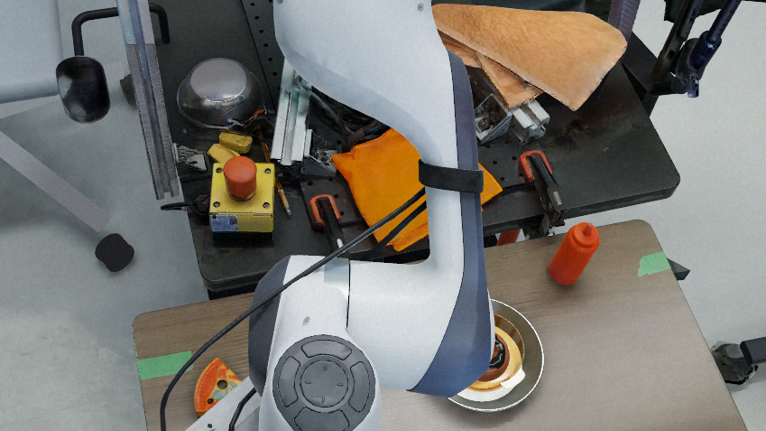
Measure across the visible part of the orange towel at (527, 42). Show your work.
Real size ≈ 11.9 cm
Edges: (523, 103), (530, 9)
Size in pixels = √((530 - 523)² + (103 - 9)²) = 94 px
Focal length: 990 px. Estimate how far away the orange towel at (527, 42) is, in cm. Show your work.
Depth = focal length × real size / size in pixels = 990 × 11.9 / 94 = 125.3 cm
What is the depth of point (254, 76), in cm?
130.4
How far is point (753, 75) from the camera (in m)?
2.25
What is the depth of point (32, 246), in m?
1.99
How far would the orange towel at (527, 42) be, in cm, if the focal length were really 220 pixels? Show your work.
Depth = focal length × real size / size in pixels = 220 × 11.9 / 94 = 27.9 cm
